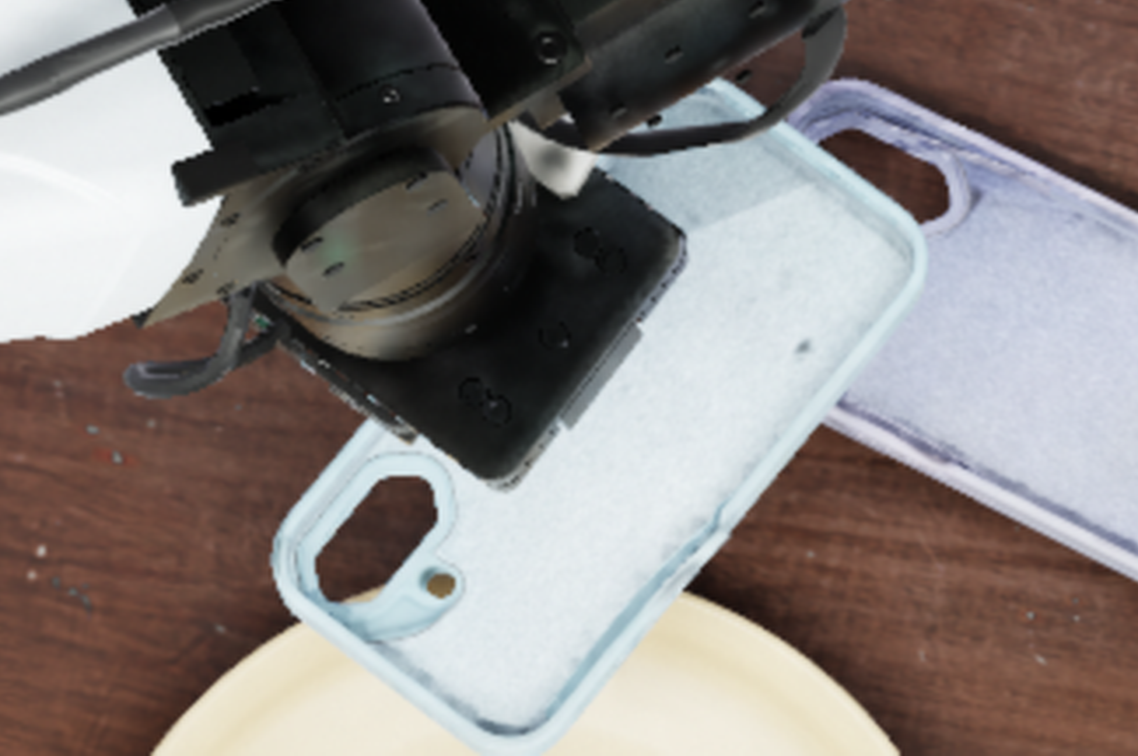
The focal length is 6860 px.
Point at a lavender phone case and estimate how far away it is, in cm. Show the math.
Pixel: (1017, 334)
Endpoints: (971, 496), (1117, 203)
Span in the image = √((1117 - 971)² + (496 - 203)²) = 327 px
Actual span ≈ 7.7 cm
Distance = focal length · actual span / span in the image = 6860 · 7.7 / 327 = 161.5 cm
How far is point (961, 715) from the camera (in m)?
1.543
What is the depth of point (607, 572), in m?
1.475
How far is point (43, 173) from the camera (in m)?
1.181
